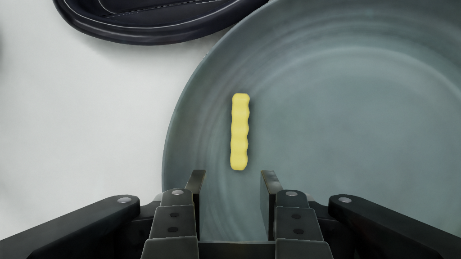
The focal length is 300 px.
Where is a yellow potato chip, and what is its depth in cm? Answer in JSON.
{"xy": [238, 144], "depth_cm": 20.2}
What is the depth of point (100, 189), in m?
0.242
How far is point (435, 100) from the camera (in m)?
0.195
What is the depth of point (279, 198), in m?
0.107
